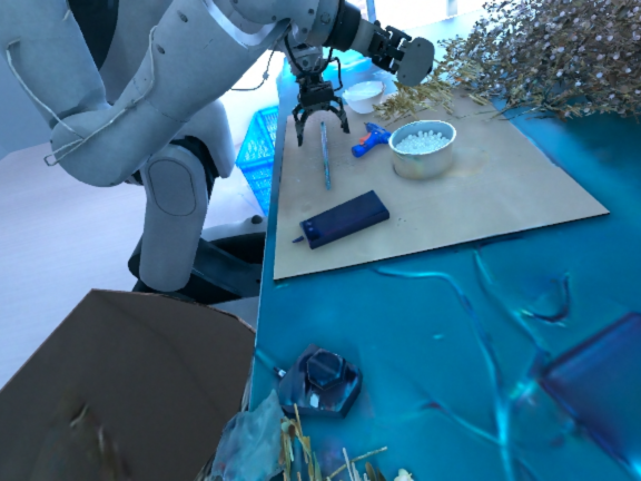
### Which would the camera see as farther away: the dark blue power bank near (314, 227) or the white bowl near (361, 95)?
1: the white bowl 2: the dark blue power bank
1

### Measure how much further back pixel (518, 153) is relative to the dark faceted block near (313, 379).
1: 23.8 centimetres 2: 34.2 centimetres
1

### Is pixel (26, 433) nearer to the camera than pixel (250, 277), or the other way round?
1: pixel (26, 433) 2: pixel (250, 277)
1

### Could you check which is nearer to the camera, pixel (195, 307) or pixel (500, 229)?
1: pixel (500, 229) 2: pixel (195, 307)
1

